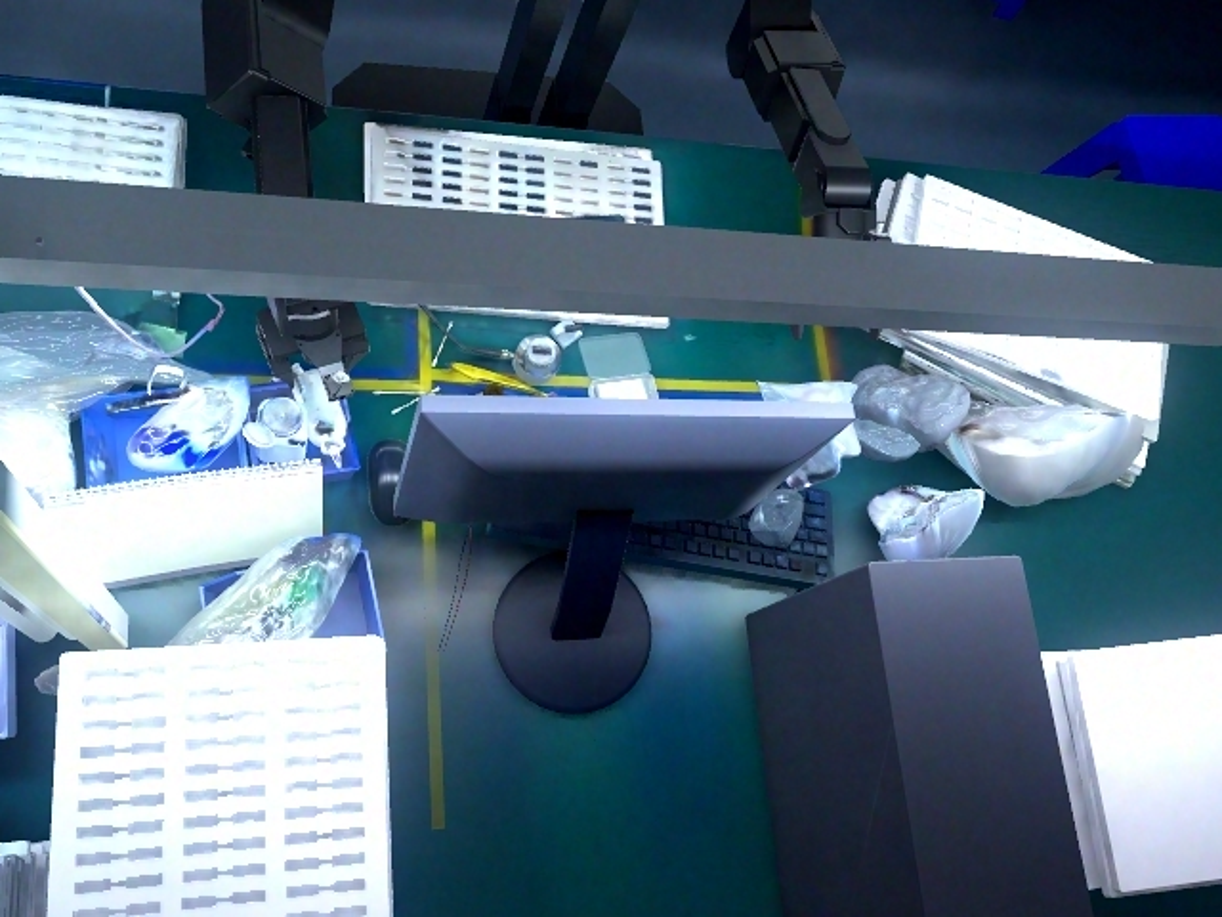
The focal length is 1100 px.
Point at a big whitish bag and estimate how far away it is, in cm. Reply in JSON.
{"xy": [1079, 442], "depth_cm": 139.9}
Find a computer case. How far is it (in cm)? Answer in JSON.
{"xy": [942, 709], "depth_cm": 109.5}
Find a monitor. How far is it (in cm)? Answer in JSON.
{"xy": [621, 453], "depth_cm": 108.4}
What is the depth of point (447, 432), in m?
1.02
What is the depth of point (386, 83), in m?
2.09
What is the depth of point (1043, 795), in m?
1.10
